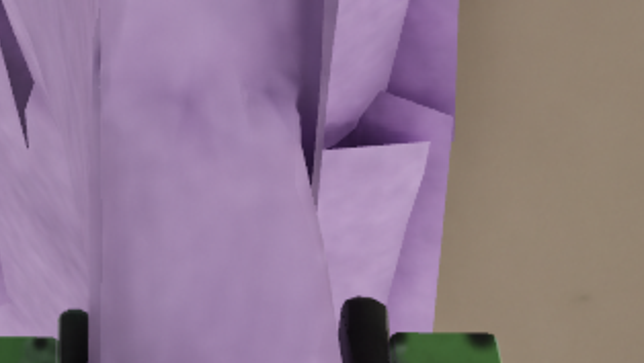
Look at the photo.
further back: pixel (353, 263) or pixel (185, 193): pixel (353, 263)
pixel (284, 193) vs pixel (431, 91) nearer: pixel (284, 193)
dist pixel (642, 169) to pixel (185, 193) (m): 0.298
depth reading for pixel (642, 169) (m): 0.374
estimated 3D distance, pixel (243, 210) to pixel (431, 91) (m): 0.219
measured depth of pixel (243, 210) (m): 0.085
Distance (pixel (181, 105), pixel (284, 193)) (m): 0.007
